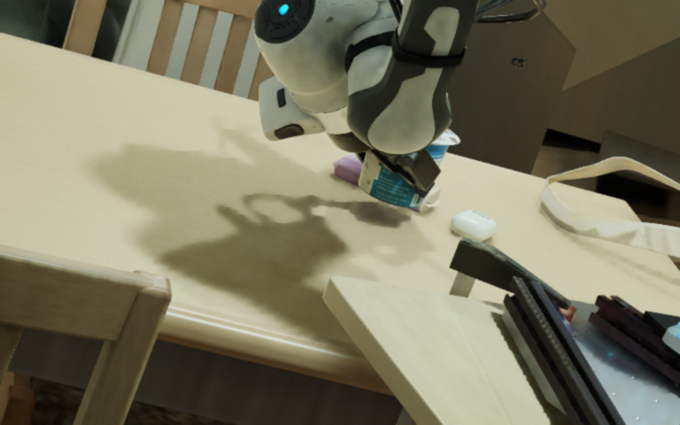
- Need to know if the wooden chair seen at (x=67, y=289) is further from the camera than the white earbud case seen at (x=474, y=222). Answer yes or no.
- no
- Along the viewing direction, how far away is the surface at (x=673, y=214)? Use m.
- 4.68m
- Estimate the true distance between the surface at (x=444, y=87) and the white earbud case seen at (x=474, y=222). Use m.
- 0.39m
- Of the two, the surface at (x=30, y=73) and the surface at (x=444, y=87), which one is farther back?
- the surface at (x=30, y=73)
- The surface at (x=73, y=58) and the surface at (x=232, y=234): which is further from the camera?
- the surface at (x=73, y=58)
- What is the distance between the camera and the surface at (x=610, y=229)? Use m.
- 2.88m
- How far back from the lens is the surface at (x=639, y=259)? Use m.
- 2.91m
